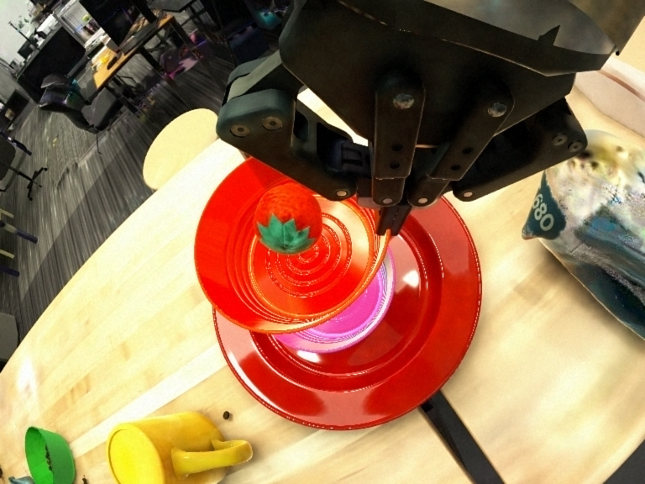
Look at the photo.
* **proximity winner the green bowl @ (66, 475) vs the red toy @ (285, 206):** The red toy.
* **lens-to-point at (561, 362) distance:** 215 mm.
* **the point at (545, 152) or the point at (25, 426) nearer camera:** The point at (545, 152).
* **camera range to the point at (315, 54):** 64 mm.
